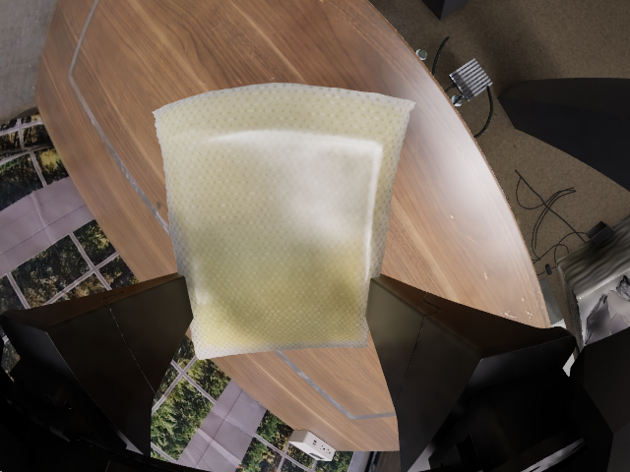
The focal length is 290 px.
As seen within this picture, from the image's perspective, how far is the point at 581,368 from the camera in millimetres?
30

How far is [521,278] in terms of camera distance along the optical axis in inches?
11.36

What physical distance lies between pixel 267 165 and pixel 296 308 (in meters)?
0.05

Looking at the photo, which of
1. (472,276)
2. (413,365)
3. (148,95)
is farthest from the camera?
(148,95)

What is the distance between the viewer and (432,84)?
23.4 cm

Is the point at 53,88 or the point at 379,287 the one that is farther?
the point at 53,88

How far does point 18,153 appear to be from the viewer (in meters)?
0.43

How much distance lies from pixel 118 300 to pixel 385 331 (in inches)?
3.02

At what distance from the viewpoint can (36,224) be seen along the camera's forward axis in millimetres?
456

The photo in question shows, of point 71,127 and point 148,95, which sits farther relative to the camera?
point 71,127

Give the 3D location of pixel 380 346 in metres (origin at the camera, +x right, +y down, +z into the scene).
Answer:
(0.021, 0.036, 0.086)

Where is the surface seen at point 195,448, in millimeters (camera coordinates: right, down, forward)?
(-287, 512, 508)

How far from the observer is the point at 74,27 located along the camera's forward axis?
33.3 cm

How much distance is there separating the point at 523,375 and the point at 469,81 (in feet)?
2.63

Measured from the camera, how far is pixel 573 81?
405 millimetres

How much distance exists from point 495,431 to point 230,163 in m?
0.09

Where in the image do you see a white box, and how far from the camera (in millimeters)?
(310, 442), 677 millimeters

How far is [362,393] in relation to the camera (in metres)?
0.51
